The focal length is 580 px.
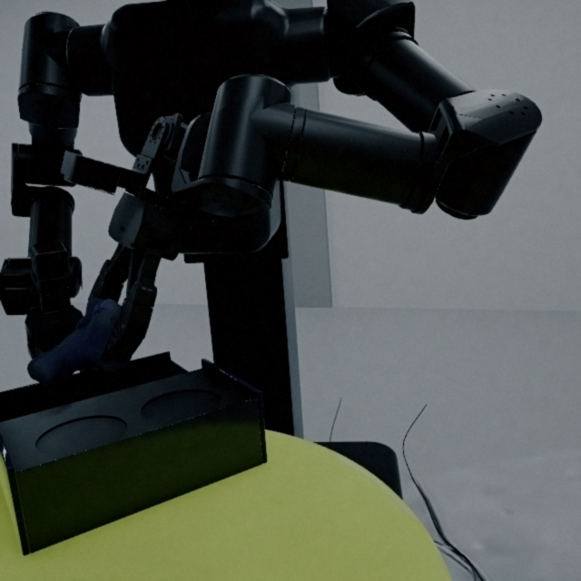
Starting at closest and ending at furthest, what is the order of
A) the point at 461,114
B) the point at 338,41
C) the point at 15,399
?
the point at 461,114 → the point at 15,399 → the point at 338,41

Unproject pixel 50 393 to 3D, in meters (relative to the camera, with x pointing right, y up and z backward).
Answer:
(-0.303, -0.130, -0.727)

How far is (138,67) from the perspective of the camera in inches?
31.60

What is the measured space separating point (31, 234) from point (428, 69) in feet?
2.467

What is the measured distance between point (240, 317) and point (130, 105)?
438mm

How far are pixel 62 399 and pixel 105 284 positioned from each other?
6.83 inches

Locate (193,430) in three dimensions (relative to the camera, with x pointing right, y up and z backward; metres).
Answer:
(-0.095, -0.138, -0.567)

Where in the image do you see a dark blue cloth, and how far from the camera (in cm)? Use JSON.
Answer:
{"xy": [46, 371], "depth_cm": 58.4}

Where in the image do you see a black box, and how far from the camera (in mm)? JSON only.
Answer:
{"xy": [54, 476], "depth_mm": 499}

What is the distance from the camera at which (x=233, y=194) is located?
54.6 centimetres

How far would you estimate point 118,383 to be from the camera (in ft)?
2.539

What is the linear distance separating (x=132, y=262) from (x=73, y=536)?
277 mm

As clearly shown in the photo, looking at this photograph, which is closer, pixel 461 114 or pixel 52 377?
pixel 461 114

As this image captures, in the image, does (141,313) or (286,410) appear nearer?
(141,313)

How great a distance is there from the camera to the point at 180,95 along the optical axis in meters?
0.806

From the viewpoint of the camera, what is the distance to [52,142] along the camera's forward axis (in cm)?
104.7

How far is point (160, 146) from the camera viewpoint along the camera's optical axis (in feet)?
1.977

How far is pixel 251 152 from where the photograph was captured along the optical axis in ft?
1.778

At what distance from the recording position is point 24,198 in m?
1.111
